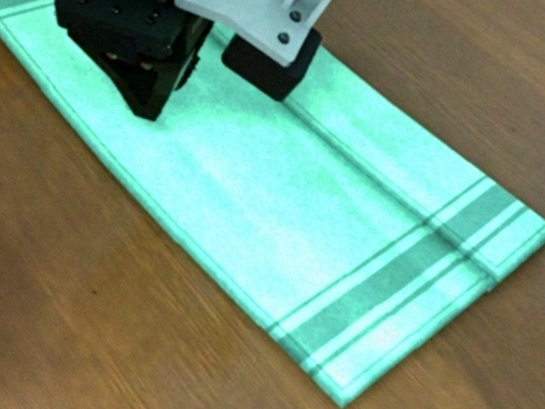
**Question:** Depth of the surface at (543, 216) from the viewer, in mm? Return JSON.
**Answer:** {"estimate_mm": 621}

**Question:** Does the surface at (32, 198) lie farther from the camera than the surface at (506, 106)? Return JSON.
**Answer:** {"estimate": false}

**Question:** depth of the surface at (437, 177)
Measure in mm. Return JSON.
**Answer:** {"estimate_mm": 616}

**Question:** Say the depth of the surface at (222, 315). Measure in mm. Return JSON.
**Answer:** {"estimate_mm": 516}

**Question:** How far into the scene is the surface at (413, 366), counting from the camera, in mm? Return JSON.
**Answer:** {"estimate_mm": 514}

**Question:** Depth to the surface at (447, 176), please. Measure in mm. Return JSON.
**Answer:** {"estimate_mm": 619}

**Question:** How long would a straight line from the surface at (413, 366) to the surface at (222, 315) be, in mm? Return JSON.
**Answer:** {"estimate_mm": 121}

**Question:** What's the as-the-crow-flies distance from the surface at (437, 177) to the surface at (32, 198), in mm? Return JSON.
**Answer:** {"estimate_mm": 284}

